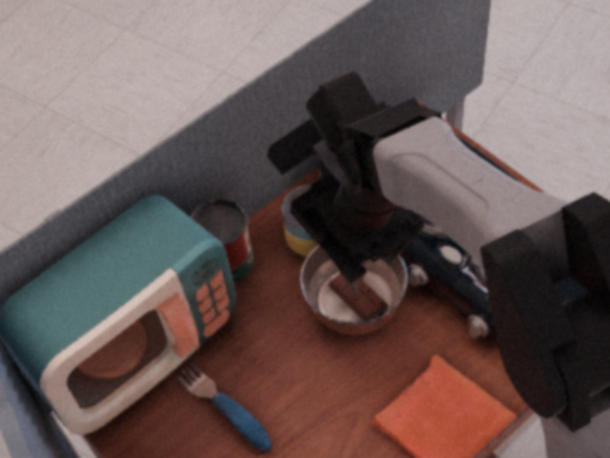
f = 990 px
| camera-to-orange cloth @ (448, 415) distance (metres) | 1.03 |
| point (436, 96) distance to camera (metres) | 1.37 |
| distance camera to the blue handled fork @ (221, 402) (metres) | 1.05 |
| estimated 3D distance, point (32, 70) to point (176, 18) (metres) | 0.38 |
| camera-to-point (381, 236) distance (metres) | 0.98 |
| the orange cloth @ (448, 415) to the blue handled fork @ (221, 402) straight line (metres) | 0.24 |
